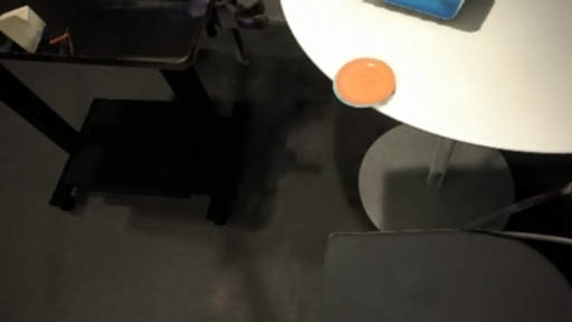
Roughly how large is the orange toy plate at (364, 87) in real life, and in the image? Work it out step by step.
Physical size ≈ 9.7 cm
Edges: (335, 81), (395, 81)
Size in pixels = 395 - 335 = 60 px
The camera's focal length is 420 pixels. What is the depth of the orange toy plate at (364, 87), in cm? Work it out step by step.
Distance from the camera = focal length × physical size / size in pixels = 420 × 9.7 / 60 = 67.9 cm
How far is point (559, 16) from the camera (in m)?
0.71
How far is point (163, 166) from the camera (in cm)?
173.6
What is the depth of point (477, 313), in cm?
77.0
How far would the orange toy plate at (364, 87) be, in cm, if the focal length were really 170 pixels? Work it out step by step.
Distance from the camera = focal length × physical size / size in pixels = 170 × 9.7 / 60 = 27.5 cm
